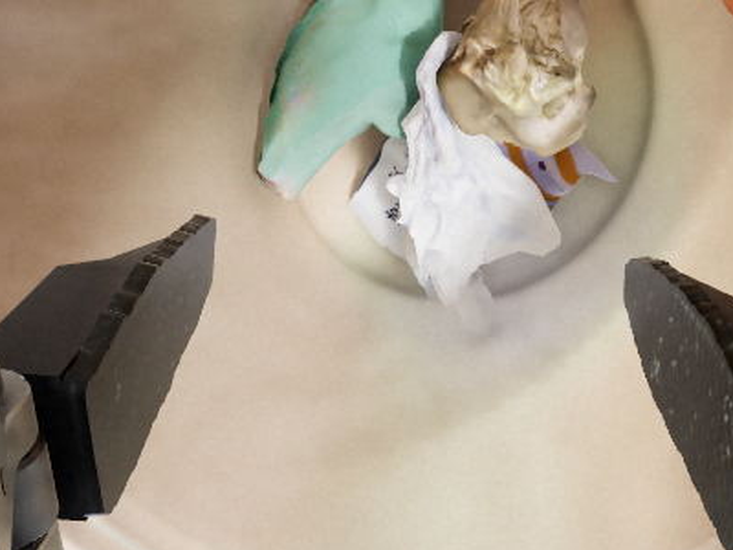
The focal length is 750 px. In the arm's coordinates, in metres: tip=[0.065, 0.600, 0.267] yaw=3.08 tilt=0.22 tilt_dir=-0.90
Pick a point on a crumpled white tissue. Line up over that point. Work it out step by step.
Crumpled white tissue: at (473, 189)
Spot straight below the gripper: (480, 140)
Gap right in the image ≈ -0.001 m
Gap up in the image ≈ -0.021 m
Image right, in the arm's axes = (cos(yaw), sin(yaw)) = (cos(3.08), sin(3.08)) = (-0.998, 0.062)
Image up, in the arm's axes = (-sin(yaw), cos(yaw)) = (-0.062, -0.998)
Move = gap right * image right + gap up * image up = -0.001 * (-0.998, 0.062) + (-0.021) * (-0.062, -0.998) = (0.002, 0.021) m
Target = tip + move = (0.065, 0.600) + (0.002, 0.021) = (0.067, 0.621) m
Length of the move = sqrt(0.002^2 + 0.021^2) = 0.021 m
Lined up before the move (within 0.02 m)? 0.021 >= 0.02, so no
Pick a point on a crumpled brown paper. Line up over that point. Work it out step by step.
Crumpled brown paper: at (504, 87)
Spot straight below the gripper: (480, 140)
Gap right in the image ≈ 0.009 m
Gap up in the image ≈ 0.025 m
Image right, in the arm's axes = (cos(yaw), sin(yaw)) = (cos(3.08), sin(3.08)) = (-0.998, 0.062)
Image up, in the arm's axes = (-sin(yaw), cos(yaw)) = (-0.062, -0.998)
Move = gap right * image right + gap up * image up = 0.009 * (-0.998, 0.062) + 0.025 * (-0.062, -0.998) = (-0.011, -0.024) m
Target = tip + move = (0.065, 0.600) + (-0.011, -0.024) = (0.054, 0.576) m
Length of the move = sqrt((-0.011)^2 + (-0.024)^2) = 0.026 m
Lined up before the move (within 0.02 m)? 0.026 >= 0.02, so no
